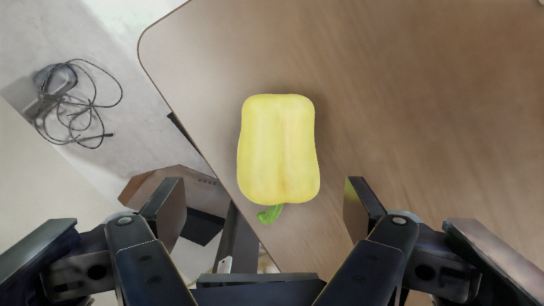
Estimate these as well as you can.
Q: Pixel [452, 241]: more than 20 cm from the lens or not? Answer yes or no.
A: No
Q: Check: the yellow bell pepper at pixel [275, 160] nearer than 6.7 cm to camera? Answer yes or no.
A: No
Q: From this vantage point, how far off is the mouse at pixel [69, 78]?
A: 87.5 cm
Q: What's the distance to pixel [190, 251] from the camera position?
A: 108.8 cm
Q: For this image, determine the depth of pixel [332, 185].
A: 21.5 cm
